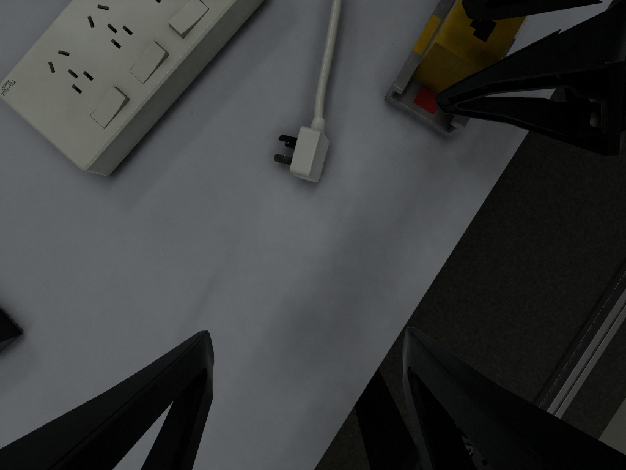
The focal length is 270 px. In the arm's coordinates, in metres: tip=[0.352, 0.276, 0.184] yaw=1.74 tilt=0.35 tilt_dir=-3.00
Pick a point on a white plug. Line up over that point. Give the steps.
White plug: at (313, 148)
Where the gripper would land: (307, 271)
Offset right in the picture ≈ 0.006 m
Offset up in the picture ≈ 0.095 m
Picture right, in the arm's axes = (cos(yaw), sin(yaw)) = (cos(1.74), sin(1.74)) = (-0.168, 0.986)
Picture up, in the arm's axes = (-sin(yaw), cos(yaw)) = (-0.986, -0.168)
Move = offset right × picture right + offset up × picture up = 0.006 × (-0.168, 0.986) + 0.095 × (-0.986, -0.168) = (-0.095, -0.010) m
New position = tip + move = (0.352, 0.276) + (-0.095, -0.010) = (0.257, 0.266) m
Length of the move = √((-0.095)² + (-0.010)²) = 0.096 m
Lined up already (within 0.02 m)? 0.096 ≥ 0.02, so no
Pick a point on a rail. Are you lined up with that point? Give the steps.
Rail: at (426, 111)
Where the gripper would land: (307, 271)
Offset right in the picture ≈ 0.100 m
Offset up in the picture ≈ 0.131 m
Picture right, in the arm's axes = (cos(yaw), sin(yaw)) = (cos(1.74), sin(1.74)) = (-0.168, 0.986)
Picture up, in the arm's axes = (-sin(yaw), cos(yaw)) = (-0.986, -0.168)
Move = offset right × picture right + offset up × picture up = 0.100 × (-0.168, 0.986) + 0.131 × (-0.986, -0.168) = (-0.146, 0.077) m
New position = tip + move = (0.352, 0.276) + (-0.146, 0.077) = (0.206, 0.353) m
Length of the move = √((-0.146)² + 0.077²) = 0.165 m
Lined up (within 0.02 m)? 0.165 ≥ 0.02, so no
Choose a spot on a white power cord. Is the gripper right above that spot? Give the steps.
White power cord: at (323, 74)
Where the gripper would land: (307, 271)
Offset right in the picture ≈ 0.014 m
Offset up in the picture ≈ 0.154 m
Picture right, in the arm's axes = (cos(yaw), sin(yaw)) = (cos(1.74), sin(1.74)) = (-0.168, 0.986)
Picture up, in the arm's axes = (-sin(yaw), cos(yaw)) = (-0.986, -0.168)
Move = offset right × picture right + offset up × picture up = 0.014 × (-0.168, 0.986) + 0.154 × (-0.986, -0.168) = (-0.154, -0.012) m
New position = tip + move = (0.352, 0.276) + (-0.154, -0.012) = (0.198, 0.264) m
Length of the move = √((-0.154)² + (-0.012)²) = 0.154 m
Lined up (within 0.02 m)? 0.154 ≥ 0.02, so no
